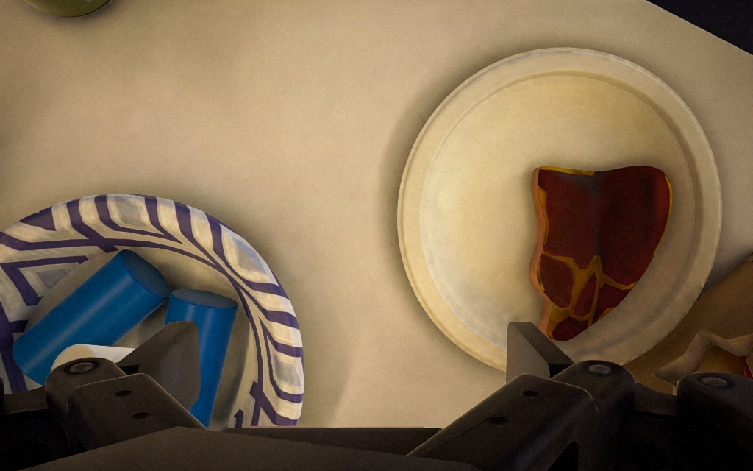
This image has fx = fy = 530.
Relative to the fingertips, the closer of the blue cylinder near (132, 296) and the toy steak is the blue cylinder.
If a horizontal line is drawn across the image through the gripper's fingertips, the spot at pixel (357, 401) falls below it.
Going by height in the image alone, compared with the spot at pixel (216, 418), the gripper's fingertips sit higher.
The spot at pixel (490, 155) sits 133 mm from the gripper's fingertips.
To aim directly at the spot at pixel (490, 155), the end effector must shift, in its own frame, up.
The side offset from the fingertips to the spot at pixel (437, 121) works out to 34 mm to the right.
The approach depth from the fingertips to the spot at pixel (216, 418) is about 86 mm.
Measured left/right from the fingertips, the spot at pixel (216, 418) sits 69 mm to the left.
